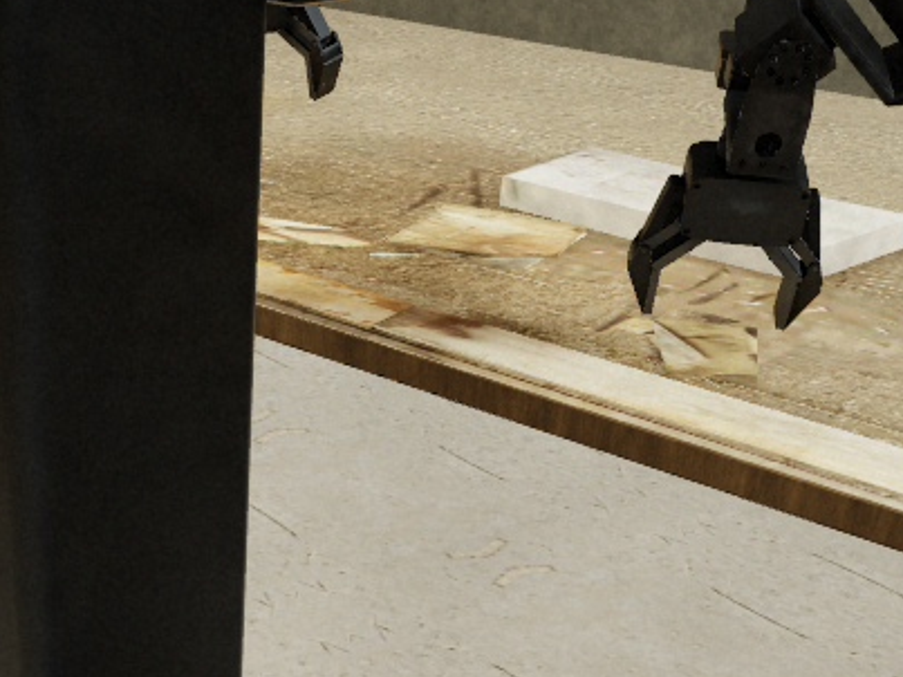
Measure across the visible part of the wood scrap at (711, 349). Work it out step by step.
True size ~ 6.9 cm
Edges: (659, 344), (757, 355)
Size in the image = sqrt((757 - 659)**2 + (355 - 344)**2) = 99 px
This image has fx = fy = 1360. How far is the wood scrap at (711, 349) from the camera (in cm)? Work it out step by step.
Depth = focal length * true size / size in the image = 1360 * 6.9 / 99 = 94.8 cm
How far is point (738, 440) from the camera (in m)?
0.851
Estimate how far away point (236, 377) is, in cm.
75.5
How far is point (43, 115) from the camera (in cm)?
58.2
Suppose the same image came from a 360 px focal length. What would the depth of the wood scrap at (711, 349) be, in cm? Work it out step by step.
Depth = focal length * true size / size in the image = 360 * 6.9 / 99 = 25.1 cm
